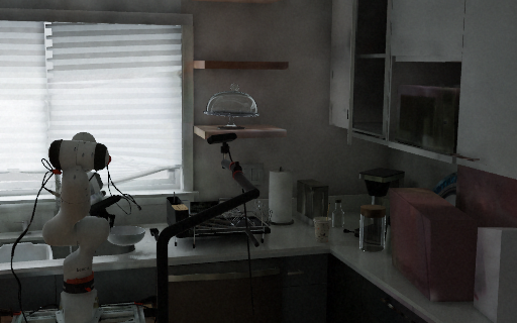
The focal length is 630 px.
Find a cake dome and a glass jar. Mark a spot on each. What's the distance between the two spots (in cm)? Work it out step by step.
Cake dome: at (247, 104), depth ≈ 319.2 cm
Glass jar: at (372, 228), depth ≈ 293.0 cm
Offset in the image plane ≈ 83.3 cm
Depth offset = 319.2 − 293.0 = 26.2 cm
Straight-line distance = √(offset in the image plane² + depth offset²) = √(83.3² + 26.2²) = 87.3 cm
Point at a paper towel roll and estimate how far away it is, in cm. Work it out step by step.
Location: (280, 191)
Opposite edges: (280, 171), (280, 223)
Size in pixels = 223 − 171 = 52 px
Real size ≈ 28.2 cm
Distance from the camera = focal length × real size ÷ size in pixels = 630 × 28.2 ÷ 52 = 341.7 cm
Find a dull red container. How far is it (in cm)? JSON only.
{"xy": [429, 259], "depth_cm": 232.9}
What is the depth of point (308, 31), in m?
3.546
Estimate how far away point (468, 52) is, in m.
2.326
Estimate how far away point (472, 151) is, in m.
2.323
